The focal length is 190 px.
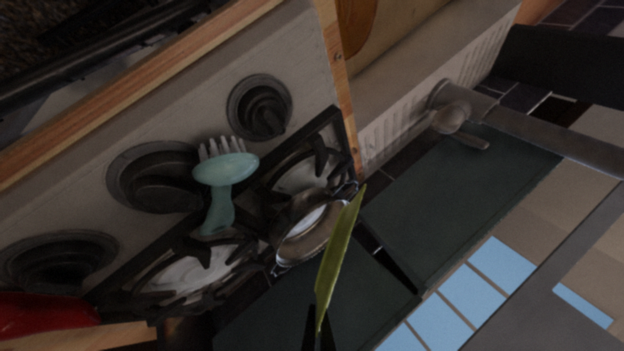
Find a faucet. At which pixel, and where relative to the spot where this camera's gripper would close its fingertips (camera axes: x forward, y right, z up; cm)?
(569, 145), offset (9.4, 26.9, 10.7)

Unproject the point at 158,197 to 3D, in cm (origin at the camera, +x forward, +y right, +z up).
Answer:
(10.9, -8.9, -1.2)

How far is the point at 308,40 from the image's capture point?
0.126 metres

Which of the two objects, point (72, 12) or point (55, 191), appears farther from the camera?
point (72, 12)

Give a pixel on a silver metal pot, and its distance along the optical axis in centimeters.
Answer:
[291, 243], 23.6 centimeters

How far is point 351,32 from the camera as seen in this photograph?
0.738 ft

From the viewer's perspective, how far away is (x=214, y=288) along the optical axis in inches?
9.60

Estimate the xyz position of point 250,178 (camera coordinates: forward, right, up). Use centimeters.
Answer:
(15.7, -5.1, -0.2)

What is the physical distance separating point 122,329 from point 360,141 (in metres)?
0.355

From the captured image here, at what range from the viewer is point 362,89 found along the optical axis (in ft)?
0.920

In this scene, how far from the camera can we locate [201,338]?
255 millimetres

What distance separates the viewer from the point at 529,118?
221 millimetres

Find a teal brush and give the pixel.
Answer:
(210, 172)

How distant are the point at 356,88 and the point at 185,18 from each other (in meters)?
0.220

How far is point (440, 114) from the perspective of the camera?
10.22 inches

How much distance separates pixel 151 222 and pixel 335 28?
0.201 meters

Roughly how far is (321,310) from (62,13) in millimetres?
679

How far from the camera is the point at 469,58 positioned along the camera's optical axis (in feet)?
0.932

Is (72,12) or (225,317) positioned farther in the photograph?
(72,12)

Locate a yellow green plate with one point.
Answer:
(331,257)

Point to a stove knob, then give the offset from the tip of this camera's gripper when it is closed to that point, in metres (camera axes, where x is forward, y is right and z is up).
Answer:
[158, 179], offset (0.003, -0.092, 0.073)

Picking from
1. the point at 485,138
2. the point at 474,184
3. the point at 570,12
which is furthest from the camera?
the point at 570,12
